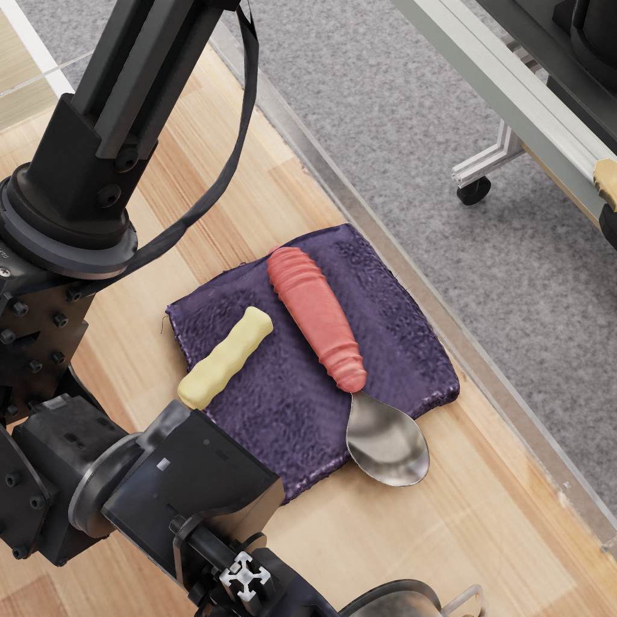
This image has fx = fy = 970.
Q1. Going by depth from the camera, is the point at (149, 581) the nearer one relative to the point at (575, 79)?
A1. yes

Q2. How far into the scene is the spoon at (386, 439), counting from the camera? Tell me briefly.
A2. Depth: 41.8 cm.

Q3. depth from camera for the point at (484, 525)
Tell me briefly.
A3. 41.0 cm or so.

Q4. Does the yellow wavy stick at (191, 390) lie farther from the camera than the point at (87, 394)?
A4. yes

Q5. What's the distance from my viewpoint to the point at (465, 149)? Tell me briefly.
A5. Its depth is about 125.0 cm.

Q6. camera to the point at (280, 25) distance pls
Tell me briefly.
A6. 137.4 cm or so.

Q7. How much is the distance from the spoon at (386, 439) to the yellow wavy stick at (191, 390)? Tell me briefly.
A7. Approximately 8.7 cm.

